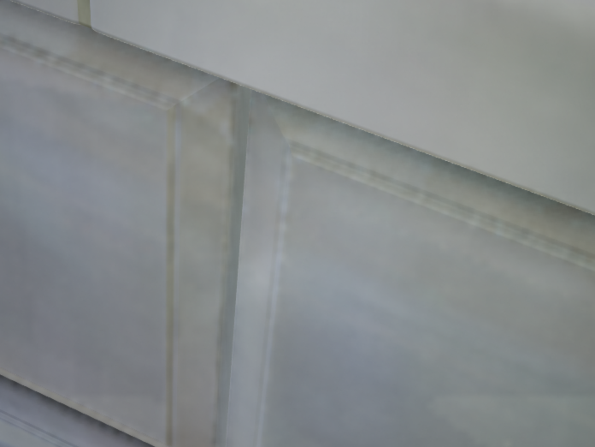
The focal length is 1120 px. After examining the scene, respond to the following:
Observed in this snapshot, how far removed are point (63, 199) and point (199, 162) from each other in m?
0.044

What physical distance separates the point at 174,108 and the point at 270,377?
79 millimetres

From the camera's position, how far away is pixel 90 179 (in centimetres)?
26.2

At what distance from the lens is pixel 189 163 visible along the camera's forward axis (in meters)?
0.247

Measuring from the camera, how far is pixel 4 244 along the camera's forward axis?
11.60 inches

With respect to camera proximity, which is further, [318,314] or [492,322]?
[318,314]

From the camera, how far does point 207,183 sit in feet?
0.822

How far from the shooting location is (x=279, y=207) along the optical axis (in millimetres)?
243

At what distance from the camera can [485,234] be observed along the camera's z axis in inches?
8.65

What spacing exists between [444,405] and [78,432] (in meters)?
0.139

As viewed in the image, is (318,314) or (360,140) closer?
(360,140)

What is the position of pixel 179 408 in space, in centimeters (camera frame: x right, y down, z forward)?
(-3.3, 5.1, 31.1)

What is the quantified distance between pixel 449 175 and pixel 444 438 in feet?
0.251

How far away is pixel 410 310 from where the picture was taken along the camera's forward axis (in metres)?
0.243

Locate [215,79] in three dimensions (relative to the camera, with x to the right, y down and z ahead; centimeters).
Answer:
(-1.7, -3.0, 23.0)

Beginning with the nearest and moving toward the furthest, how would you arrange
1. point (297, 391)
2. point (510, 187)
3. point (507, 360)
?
1. point (510, 187)
2. point (507, 360)
3. point (297, 391)

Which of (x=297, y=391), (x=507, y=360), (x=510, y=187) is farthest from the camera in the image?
(x=297, y=391)

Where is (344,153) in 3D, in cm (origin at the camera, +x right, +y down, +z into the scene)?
(1.0, -1.4, 22.5)

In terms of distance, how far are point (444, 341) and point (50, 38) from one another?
4.24 inches

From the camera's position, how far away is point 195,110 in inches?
9.30

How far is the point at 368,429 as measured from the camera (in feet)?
0.907

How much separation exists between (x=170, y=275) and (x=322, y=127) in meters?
0.068

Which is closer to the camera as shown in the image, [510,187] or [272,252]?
[510,187]
